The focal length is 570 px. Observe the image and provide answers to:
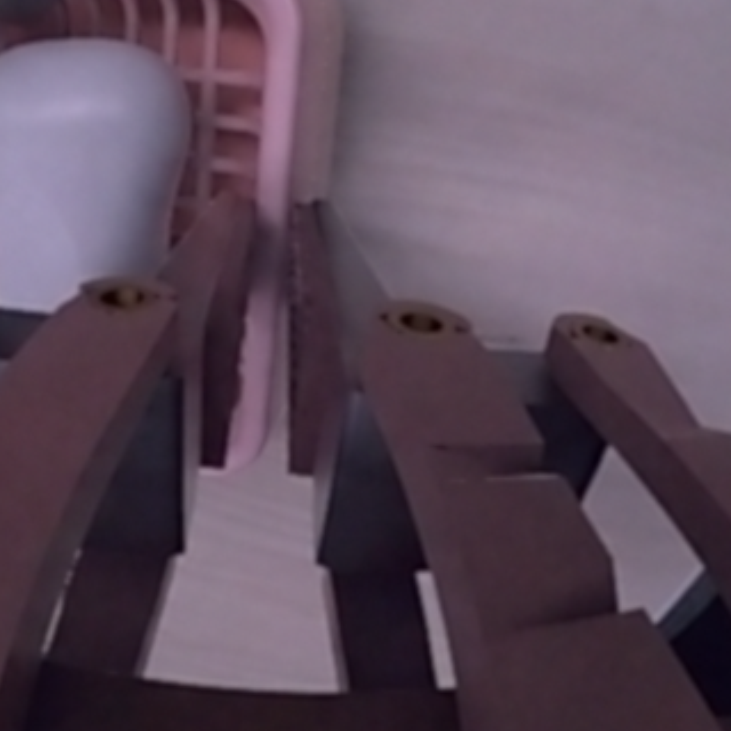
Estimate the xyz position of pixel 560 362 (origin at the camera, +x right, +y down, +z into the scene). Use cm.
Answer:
(1.8, 0.0, 5.1)

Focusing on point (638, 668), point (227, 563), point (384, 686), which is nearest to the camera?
point (638, 668)

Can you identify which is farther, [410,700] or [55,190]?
[55,190]

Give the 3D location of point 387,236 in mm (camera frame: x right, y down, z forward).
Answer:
(6, -34, 148)

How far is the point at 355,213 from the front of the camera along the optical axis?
0.476 feet

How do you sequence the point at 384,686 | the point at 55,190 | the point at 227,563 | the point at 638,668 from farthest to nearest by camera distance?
the point at 227,563
the point at 55,190
the point at 384,686
the point at 638,668

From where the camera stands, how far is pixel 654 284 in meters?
0.14

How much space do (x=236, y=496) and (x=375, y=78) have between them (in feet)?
0.50

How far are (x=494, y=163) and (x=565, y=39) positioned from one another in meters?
0.04

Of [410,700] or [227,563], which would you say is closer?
[410,700]

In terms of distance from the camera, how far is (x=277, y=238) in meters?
0.10

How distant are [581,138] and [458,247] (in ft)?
0.14

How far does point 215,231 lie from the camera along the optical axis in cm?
7.9

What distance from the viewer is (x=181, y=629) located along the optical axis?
0.900ft

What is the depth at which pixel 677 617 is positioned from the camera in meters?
1.20

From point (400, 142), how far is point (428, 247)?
2.9cm

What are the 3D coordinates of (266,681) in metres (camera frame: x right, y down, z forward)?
(-0.049, 0.184, 0.293)

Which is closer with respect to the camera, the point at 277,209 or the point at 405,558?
the point at 405,558

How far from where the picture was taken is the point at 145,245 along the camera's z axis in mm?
99

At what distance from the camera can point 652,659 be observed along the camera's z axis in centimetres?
2.1

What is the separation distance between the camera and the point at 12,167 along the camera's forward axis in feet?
0.27

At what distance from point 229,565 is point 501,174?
190 millimetres
